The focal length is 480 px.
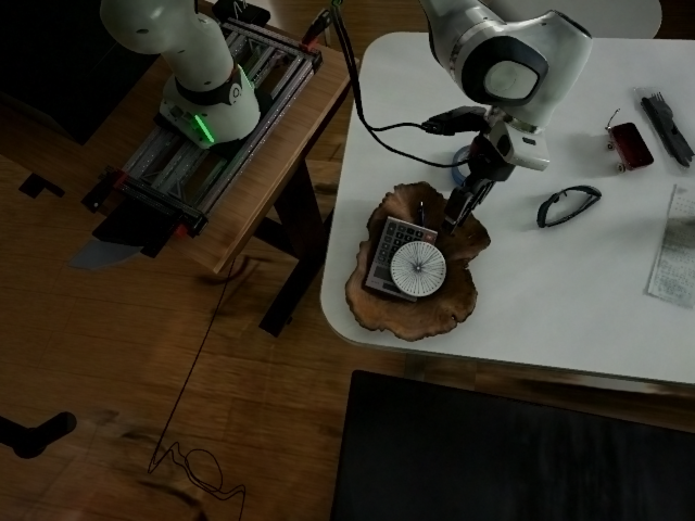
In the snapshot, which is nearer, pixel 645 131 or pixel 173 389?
pixel 645 131

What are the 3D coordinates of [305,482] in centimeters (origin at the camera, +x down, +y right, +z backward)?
(68.7, -12.9, -147.2)

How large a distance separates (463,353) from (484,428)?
25.4 cm

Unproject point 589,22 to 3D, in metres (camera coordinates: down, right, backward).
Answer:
(-0.664, 0.673, -1.325)

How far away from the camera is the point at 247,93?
96.5 cm

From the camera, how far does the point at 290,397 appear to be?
1571mm

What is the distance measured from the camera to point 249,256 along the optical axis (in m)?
1.775

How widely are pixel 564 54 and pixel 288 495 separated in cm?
138.4

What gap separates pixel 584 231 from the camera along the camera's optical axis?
0.928 metres

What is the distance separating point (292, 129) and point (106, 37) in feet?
1.521

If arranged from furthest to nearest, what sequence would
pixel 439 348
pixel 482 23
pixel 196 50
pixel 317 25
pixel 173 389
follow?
pixel 173 389 > pixel 317 25 > pixel 439 348 > pixel 196 50 > pixel 482 23

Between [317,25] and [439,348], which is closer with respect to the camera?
[439,348]

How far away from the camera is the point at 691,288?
86.8 centimetres

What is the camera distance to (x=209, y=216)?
3.262 ft

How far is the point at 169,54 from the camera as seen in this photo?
30.31 inches

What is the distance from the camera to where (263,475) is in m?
1.491

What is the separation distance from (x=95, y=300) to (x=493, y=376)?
4.763 ft
